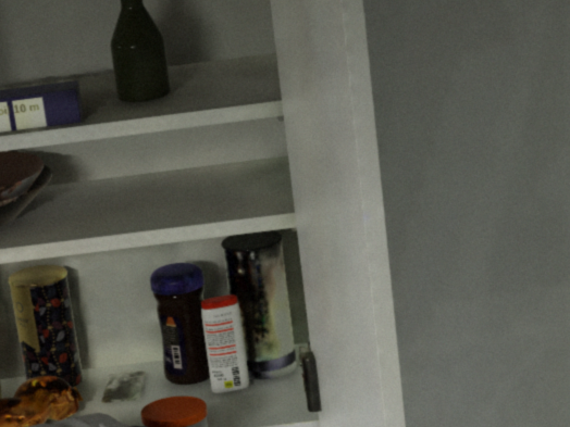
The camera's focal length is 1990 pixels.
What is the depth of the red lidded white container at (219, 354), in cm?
252.9
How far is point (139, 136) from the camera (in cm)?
251.5
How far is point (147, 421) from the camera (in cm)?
225.8
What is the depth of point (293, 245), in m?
2.562
